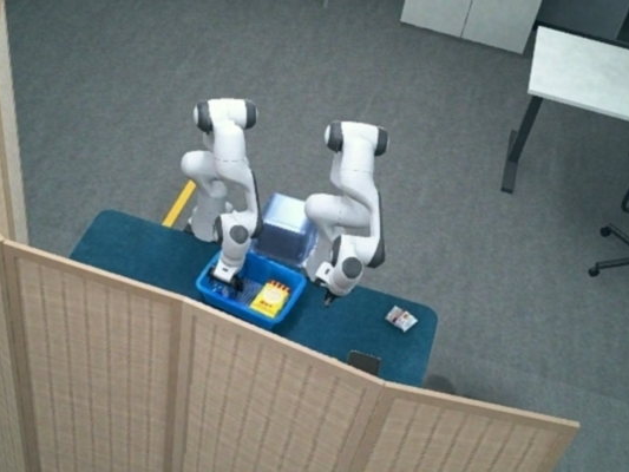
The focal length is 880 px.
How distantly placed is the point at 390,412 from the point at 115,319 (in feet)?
2.29

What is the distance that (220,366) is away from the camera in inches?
83.70

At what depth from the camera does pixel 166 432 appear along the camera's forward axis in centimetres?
240.0

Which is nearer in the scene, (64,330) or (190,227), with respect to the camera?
(64,330)

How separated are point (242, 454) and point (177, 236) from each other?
4.466ft

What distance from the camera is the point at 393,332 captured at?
332.1 cm

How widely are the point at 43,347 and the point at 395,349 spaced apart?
4.581 ft

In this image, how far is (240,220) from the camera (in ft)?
10.14

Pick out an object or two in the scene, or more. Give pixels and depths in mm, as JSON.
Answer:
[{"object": "white snack packet", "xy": [406, 322], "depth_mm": 3330}]

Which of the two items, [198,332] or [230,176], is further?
[230,176]

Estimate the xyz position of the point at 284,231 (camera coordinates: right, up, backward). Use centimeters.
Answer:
(-12.1, 1.7, -360.7)

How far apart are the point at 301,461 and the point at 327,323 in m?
1.09

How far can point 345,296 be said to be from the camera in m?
3.41

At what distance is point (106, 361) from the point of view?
2271mm

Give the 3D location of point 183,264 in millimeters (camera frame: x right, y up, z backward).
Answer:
(-505, -112, -3402)

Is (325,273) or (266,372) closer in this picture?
(266,372)

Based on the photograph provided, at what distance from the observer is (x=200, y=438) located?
2363 mm

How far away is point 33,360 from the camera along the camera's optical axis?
236.2cm
